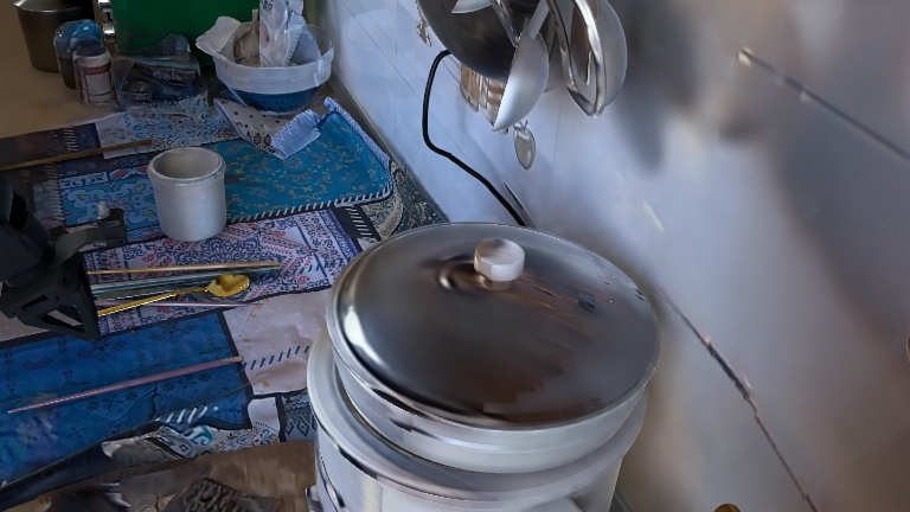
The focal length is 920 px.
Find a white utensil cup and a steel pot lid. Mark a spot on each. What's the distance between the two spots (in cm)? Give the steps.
White utensil cup: pixel (179, 198), depth ~ 116.7 cm
Steel pot lid: pixel (546, 304), depth ~ 67.1 cm
Offset across the image ~ 42.9 cm
Depth offset = 116.7 - 67.1 = 49.6 cm
Total distance = sqrt(offset across the image**2 + depth offset**2) = sqrt(42.9**2 + 49.6**2) = 65.6 cm
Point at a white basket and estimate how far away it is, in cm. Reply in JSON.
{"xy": [302, 76], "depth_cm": 143.3}
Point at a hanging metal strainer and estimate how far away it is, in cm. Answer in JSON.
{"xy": [609, 36], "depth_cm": 57.8}
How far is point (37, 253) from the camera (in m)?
0.878
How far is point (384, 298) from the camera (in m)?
0.680
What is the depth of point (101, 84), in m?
1.498
